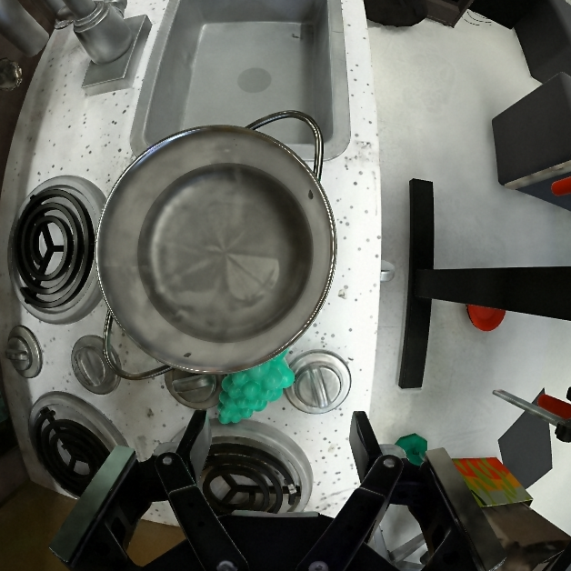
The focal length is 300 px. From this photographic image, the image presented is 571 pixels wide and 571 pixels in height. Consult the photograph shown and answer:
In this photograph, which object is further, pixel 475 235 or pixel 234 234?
pixel 475 235

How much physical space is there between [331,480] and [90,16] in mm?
452

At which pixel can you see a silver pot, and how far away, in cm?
(176,245), 20.2 cm

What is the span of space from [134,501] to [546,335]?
128.7 cm

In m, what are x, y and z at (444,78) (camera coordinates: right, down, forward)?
(0.556, -0.727, 0.786)

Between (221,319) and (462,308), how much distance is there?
84.3 centimetres

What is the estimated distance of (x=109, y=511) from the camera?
2.89 inches

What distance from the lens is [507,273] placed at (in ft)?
1.321

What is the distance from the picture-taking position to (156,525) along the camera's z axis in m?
0.224

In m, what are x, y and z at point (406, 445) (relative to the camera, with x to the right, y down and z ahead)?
(0.376, 0.499, 0.797)

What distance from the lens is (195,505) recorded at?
0.078 m

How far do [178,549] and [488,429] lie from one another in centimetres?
117.1

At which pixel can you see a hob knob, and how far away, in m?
(89, 372), 0.205 m

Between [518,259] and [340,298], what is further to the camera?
[518,259]

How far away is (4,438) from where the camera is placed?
201 millimetres

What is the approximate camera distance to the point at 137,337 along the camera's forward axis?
0.146 m

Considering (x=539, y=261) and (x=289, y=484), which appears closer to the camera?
(x=289, y=484)

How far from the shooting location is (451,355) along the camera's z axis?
0.817 meters

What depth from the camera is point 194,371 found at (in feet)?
0.478
